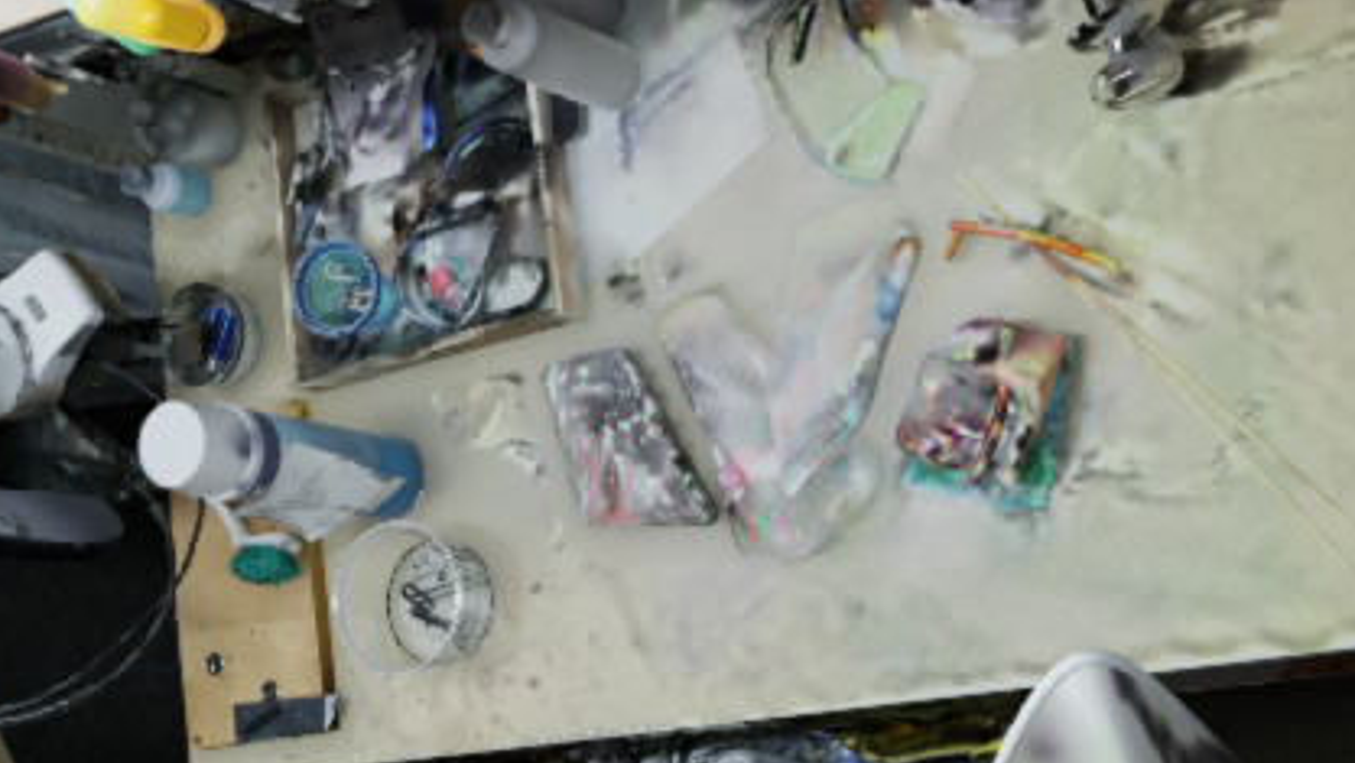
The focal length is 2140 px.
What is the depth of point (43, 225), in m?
2.18
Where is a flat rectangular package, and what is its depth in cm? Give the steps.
Position in the image: (619, 472)
Edges: (595, 351), (654, 525)
Size in the image = √((654 − 595)² + (525 − 351)²) = 184 px
Physical size ≈ 13.7 cm
Depth = focal length × physical size / size in the image = 2140 × 13.7 / 184 = 159.3 cm
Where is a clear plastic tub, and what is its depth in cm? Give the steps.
Position in the image: (391, 654)
Edges: (338, 571), (485, 639)
Size in the image = √((485 − 338)² + (639 − 571)²) = 162 px
Physical size ≈ 12.2 cm
Depth = focal length × physical size / size in the image = 2140 × 12.2 / 162 = 161.2 cm
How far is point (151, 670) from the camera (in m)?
2.96
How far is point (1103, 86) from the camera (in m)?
1.33
